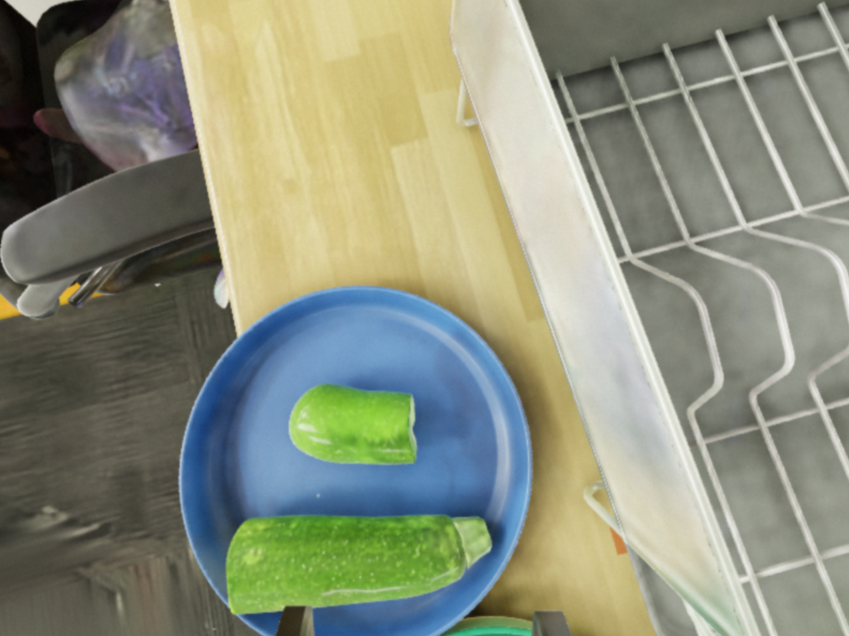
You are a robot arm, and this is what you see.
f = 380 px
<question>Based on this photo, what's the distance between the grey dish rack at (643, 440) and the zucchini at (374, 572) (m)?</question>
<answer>0.14 metres</answer>
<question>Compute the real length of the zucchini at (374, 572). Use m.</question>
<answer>0.13 metres</answer>
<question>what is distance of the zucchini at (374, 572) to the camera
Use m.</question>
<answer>0.18 metres</answer>
